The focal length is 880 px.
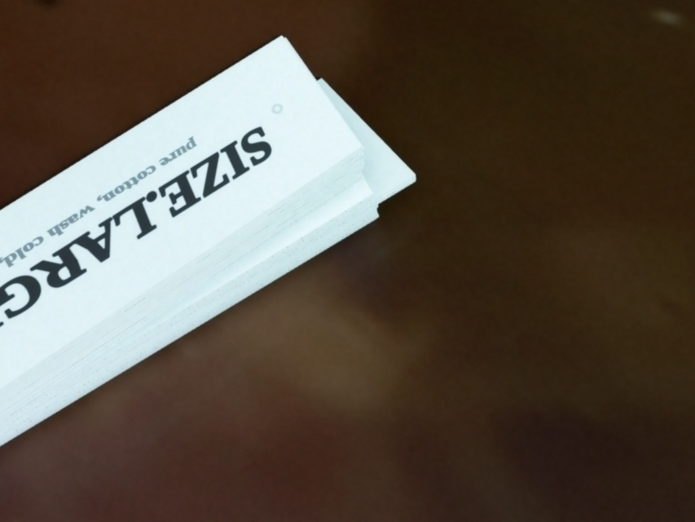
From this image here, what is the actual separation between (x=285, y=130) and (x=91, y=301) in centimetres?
5.7

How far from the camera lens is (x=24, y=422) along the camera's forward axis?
189mm

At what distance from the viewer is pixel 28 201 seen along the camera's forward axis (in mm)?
189

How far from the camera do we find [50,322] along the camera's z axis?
0.571 ft

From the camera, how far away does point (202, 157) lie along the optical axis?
0.194 m

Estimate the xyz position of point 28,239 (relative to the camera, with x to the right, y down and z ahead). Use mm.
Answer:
(-67, -5, 184)

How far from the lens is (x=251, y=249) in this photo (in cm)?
19.7

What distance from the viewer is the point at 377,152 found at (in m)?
0.217

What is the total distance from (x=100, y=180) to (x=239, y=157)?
0.031m

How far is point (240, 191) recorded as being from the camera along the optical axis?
0.190 metres

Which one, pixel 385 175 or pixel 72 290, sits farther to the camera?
pixel 385 175

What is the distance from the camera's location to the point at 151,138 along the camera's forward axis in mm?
197

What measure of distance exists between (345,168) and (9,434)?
94mm

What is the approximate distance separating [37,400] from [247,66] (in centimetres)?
8.9

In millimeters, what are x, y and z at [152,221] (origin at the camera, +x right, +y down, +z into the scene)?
(-41, -8, 186)

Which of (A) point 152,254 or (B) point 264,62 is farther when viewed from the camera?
(B) point 264,62

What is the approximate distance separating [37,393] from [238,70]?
86mm

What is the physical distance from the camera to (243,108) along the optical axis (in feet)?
0.659

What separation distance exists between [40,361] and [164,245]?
3.4 centimetres

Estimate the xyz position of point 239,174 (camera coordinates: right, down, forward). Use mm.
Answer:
(-24, -19, 192)

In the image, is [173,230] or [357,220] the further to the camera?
[357,220]
